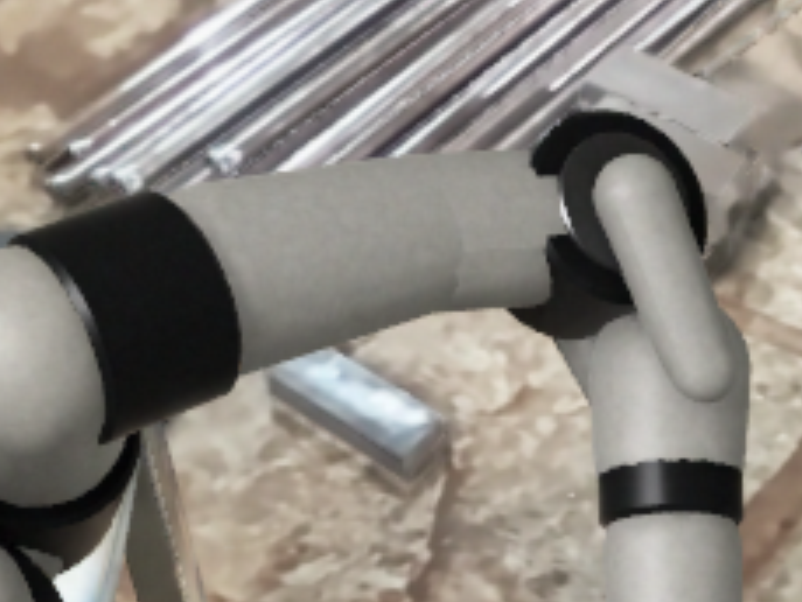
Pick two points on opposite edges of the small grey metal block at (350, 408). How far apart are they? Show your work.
True span: about 8.1 cm
Opposite edges: (335, 433), (373, 374)
Span in pixels = sqrt((373 - 335)^2 + (433 - 374)^2) = 70 px
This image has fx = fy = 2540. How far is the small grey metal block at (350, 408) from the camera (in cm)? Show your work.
Depth = focal length * true span / span in pixels = 2540 * 8.1 / 70 = 293.9 cm
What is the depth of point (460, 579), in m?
2.669
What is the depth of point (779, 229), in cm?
298.1
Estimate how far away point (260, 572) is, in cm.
269.1
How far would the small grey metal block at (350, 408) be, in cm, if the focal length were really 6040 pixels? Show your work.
Depth = focal length * true span / span in pixels = 6040 * 8.1 / 70 = 698.9 cm
